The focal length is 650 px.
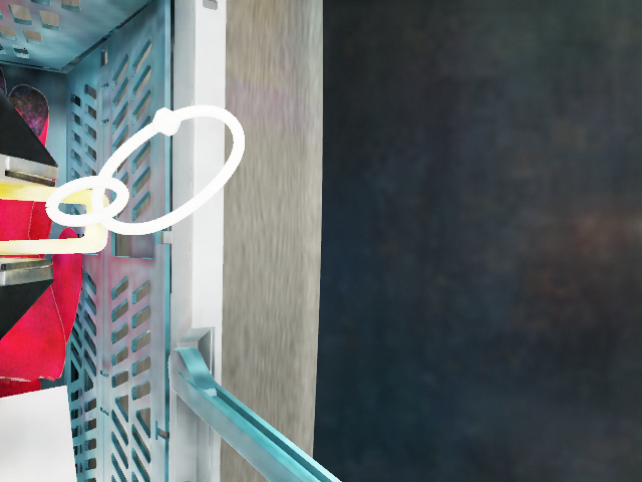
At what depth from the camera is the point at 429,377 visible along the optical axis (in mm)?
315

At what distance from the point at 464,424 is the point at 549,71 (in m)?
0.157

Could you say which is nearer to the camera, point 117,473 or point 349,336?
point 117,473

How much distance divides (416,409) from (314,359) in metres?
0.097

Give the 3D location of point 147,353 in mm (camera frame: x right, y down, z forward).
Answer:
(-59, 38, 222)

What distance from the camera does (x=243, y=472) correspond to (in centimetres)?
37.6

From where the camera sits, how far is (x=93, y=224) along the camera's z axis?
0.142 meters

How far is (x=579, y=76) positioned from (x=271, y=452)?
185mm

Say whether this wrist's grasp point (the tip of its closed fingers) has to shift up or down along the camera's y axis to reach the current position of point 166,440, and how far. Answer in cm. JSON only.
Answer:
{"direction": "down", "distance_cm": 6.9}

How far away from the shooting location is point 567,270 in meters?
0.254

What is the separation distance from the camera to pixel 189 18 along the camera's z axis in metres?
0.199

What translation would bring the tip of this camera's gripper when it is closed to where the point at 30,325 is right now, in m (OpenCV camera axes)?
(-0.042, 0.040, 0.114)

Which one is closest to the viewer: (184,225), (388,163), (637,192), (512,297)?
(184,225)

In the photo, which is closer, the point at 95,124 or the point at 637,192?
the point at 637,192

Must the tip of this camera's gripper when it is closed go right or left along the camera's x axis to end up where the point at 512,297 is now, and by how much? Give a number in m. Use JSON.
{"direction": "right", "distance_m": 0.159}

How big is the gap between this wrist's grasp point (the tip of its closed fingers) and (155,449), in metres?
0.098

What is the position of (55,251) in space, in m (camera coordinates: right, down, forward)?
(-0.059, 0.002, 0.146)

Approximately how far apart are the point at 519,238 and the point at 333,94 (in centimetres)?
16.0

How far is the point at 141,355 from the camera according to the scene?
22.7 cm

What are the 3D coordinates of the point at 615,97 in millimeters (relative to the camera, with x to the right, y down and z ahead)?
(107, -52, 238)

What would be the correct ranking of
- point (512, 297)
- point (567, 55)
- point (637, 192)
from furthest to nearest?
point (512, 297) > point (567, 55) > point (637, 192)

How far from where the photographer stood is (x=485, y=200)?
0.290 m

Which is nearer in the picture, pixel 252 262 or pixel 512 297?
pixel 512 297

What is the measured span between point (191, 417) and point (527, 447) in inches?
5.58

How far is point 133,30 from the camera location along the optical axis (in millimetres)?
233

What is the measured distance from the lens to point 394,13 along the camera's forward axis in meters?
0.340
